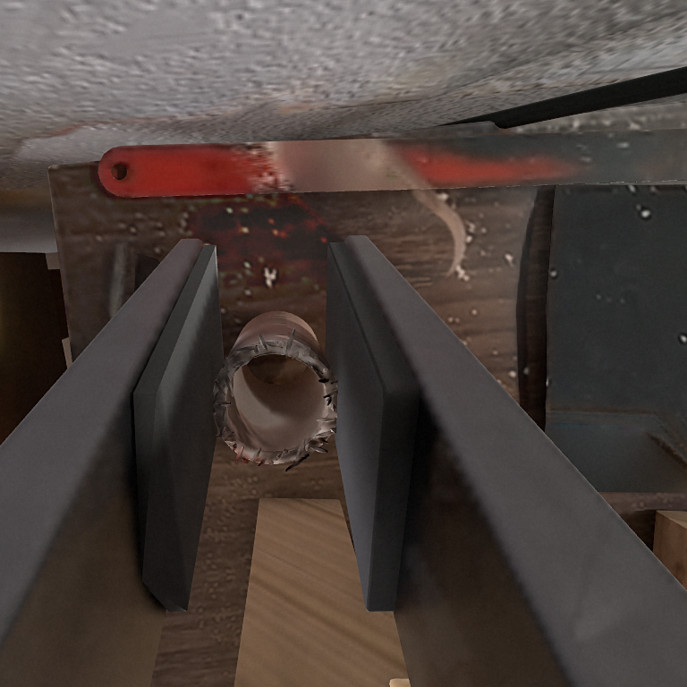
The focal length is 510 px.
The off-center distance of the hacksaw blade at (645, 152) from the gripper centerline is 0.09 m to the right.
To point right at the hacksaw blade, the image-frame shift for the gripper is up.
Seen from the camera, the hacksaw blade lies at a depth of 0.12 m.
